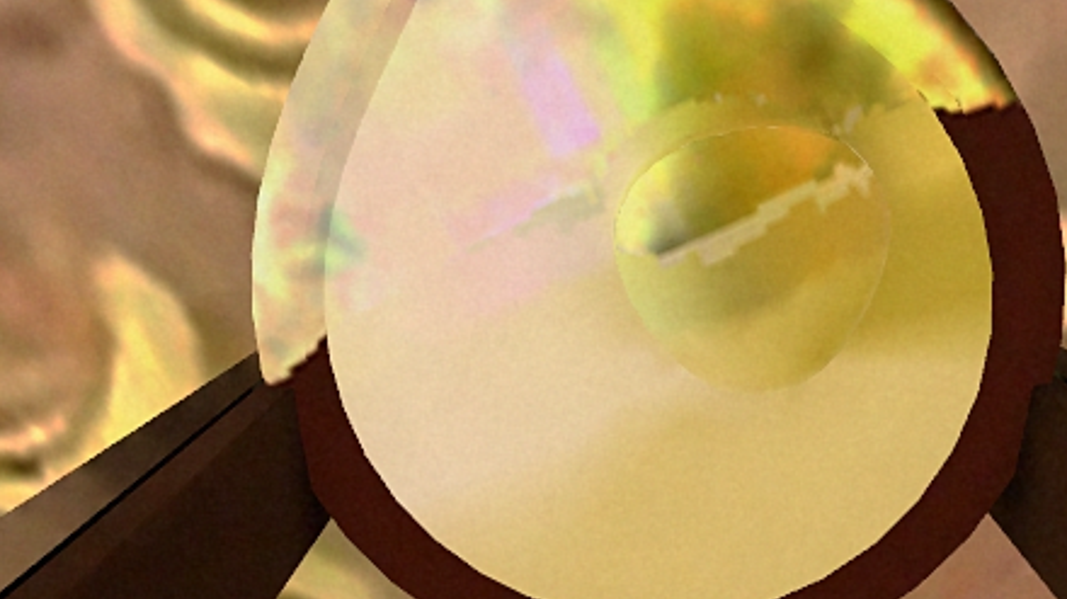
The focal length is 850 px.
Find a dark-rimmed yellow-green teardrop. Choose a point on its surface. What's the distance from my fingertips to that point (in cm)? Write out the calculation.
Where the fingertips would meet: at (659, 426), depth: about 8.5 cm
Dark-rimmed yellow-green teardrop: at (575, 411), depth: about 7.8 cm
Forward = object depth - fingertip depth = 7.8 - 8.5 = -0.7 cm
Right of the fingertips: about -0.8 cm
Down from the fingertips: about -0.1 cm
Distance = sqrt(forward^2 + right^2 + down^2) = sqrt((-0.7)^2 + (-0.8)^2 + (-0.1)^2) = 1.1 cm
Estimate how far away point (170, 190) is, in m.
0.11
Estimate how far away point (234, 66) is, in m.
0.11
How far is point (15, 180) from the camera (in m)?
0.11
